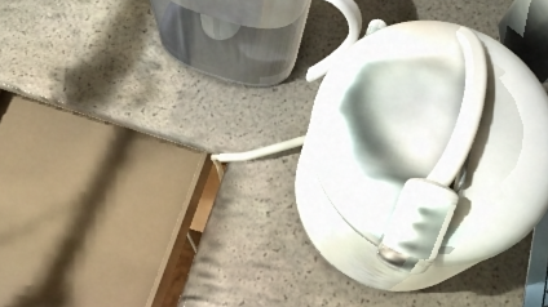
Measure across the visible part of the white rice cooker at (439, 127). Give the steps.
Physical size ≈ 30.3 cm
Edges: (396, 291), (467, 27)
Size in the image = √((467 − 396)² + (291 − 27)²) = 273 px
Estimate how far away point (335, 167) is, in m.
0.613
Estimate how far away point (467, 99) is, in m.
0.610
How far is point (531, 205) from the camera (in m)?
0.613
